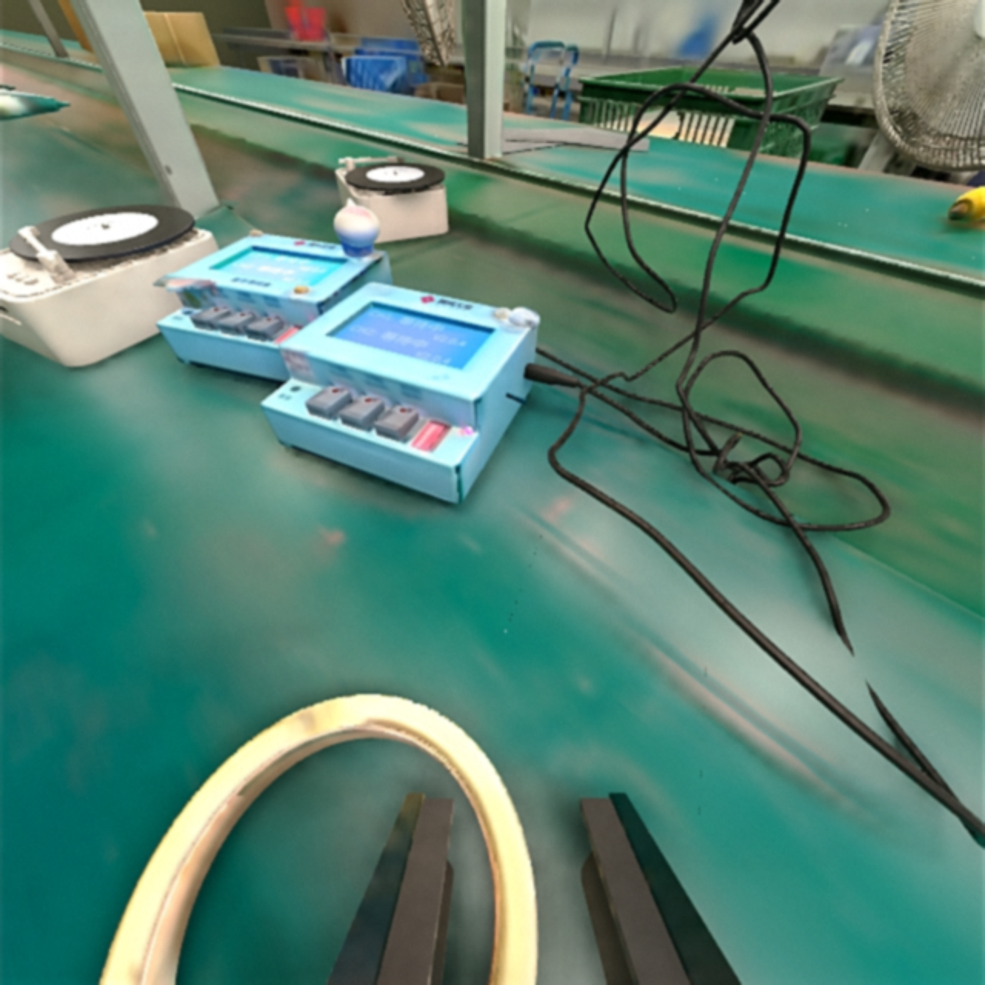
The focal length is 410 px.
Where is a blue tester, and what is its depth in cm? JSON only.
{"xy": [448, 405], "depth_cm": 17.0}
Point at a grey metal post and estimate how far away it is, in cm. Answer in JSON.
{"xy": [102, 25], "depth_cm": 32.7}
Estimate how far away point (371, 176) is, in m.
0.427
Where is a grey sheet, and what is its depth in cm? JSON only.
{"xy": [560, 134], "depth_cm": 78.1}
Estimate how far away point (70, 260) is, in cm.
24.5
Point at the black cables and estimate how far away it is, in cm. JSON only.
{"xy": [550, 374], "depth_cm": 20.8}
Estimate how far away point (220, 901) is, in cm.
10.4
